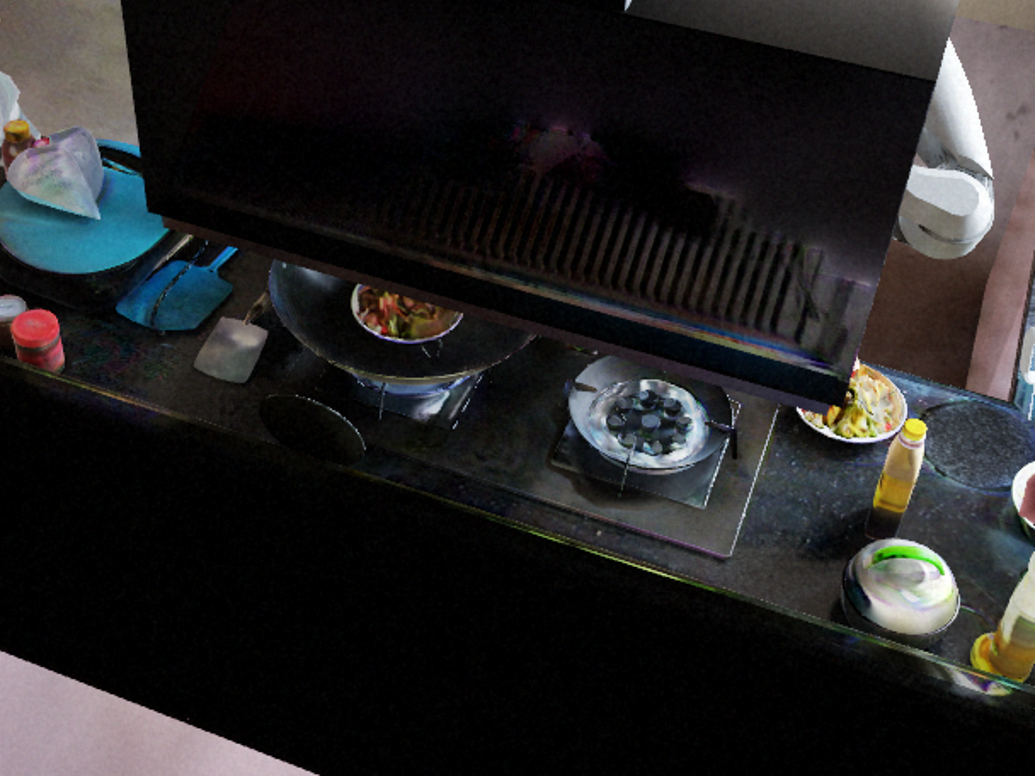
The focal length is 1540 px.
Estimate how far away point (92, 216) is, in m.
2.568
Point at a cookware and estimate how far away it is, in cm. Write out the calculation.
Position in the image: (916, 579)
Opposite edges: (846, 587), (956, 587)
Size in the image = 956 − 846 = 110 px
True size ≈ 14.1 cm
Distance = focal length × true size ÷ size in the image = 1540 × 14.1 ÷ 110 = 197.4 cm
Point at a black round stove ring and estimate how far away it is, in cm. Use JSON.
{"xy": [722, 409], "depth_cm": 232.0}
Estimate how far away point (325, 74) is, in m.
2.066
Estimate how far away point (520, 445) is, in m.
2.325
